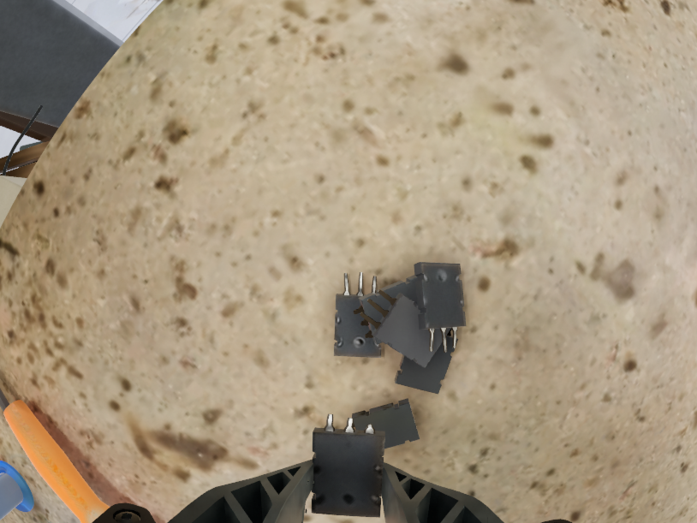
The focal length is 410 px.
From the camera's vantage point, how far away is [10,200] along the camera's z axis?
0.596ft

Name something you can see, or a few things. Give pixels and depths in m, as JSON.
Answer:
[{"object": "orange soldering iron", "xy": [55, 466], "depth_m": 0.161}, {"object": "black transistor", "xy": [440, 314], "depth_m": 0.154}]

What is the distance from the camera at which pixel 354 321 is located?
16.5 centimetres

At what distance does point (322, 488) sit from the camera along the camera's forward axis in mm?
102

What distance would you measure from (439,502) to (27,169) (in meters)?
0.693

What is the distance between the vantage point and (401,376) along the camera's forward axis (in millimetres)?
166

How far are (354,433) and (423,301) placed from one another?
63 mm

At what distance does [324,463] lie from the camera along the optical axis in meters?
0.103

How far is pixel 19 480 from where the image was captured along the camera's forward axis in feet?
0.611

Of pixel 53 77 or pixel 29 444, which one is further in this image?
pixel 53 77

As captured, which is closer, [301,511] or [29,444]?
[301,511]

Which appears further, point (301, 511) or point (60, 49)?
point (60, 49)

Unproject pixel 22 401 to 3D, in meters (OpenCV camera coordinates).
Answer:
(-0.187, 0.080, 0.175)

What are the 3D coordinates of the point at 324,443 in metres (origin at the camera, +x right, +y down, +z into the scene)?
(-0.007, 0.049, 0.103)

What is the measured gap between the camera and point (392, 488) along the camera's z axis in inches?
3.25

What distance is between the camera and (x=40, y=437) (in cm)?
16.6

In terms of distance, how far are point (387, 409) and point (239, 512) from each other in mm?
111

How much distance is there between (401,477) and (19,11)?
1.343 feet
